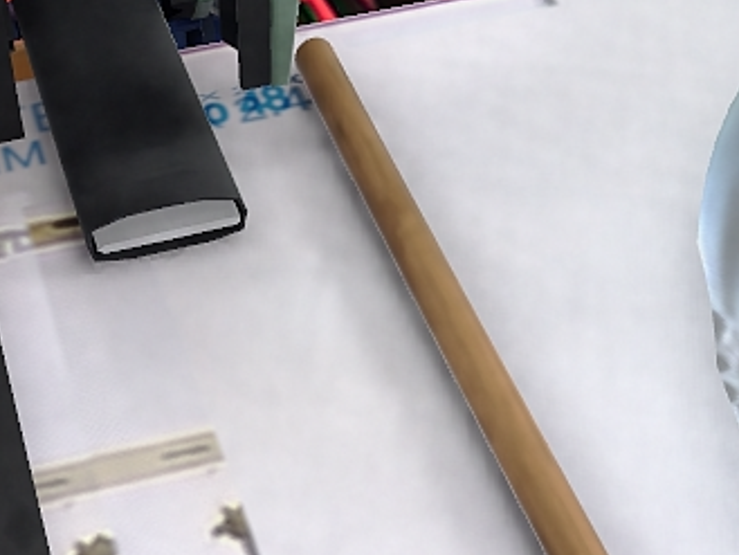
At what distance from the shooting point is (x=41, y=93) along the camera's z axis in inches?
18.30

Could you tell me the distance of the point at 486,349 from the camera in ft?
1.254

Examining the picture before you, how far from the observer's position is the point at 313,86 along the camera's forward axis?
466 millimetres

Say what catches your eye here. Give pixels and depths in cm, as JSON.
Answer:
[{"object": "brown wooden stick", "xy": [358, 144], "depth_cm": 44.1}, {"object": "short black sleeve", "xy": [97, 14], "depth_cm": 48.4}]

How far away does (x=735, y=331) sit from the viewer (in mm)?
384

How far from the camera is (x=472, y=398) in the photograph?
0.375m
